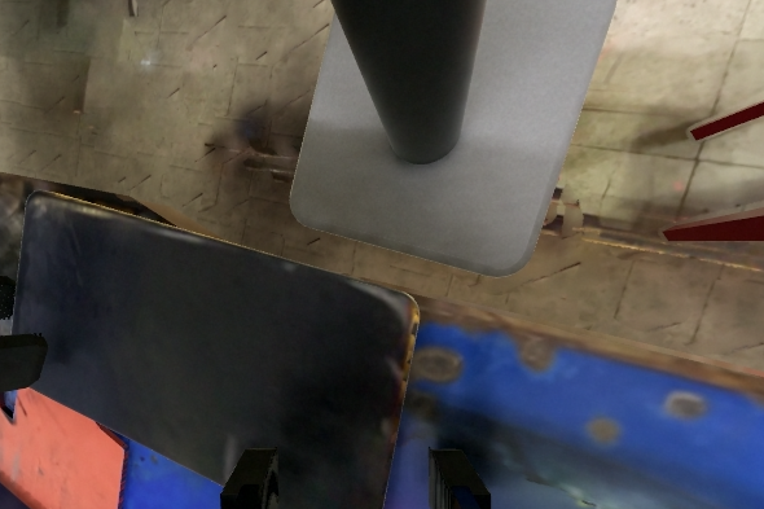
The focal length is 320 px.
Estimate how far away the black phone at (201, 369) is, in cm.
11.0
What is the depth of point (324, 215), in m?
0.638
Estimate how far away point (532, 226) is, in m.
0.532
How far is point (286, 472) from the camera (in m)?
0.096
